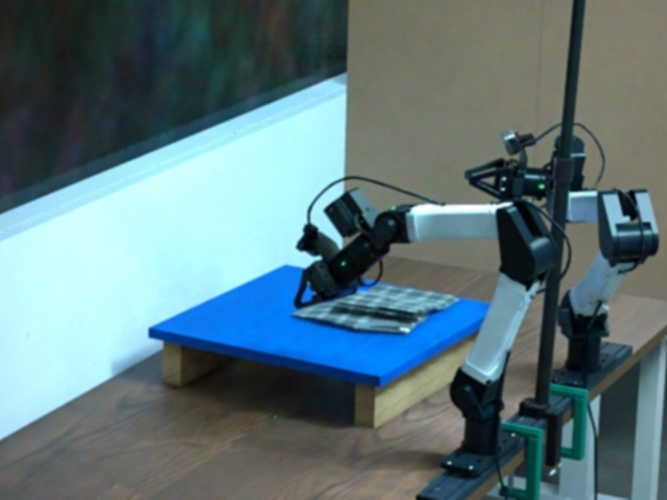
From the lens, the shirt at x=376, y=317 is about 4.4 m away.
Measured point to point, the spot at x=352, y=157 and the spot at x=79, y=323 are 1.1 m apart.
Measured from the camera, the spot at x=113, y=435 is 4.1 m away.
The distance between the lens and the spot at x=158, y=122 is 4.6 m.
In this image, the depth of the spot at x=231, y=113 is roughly 4.9 m.
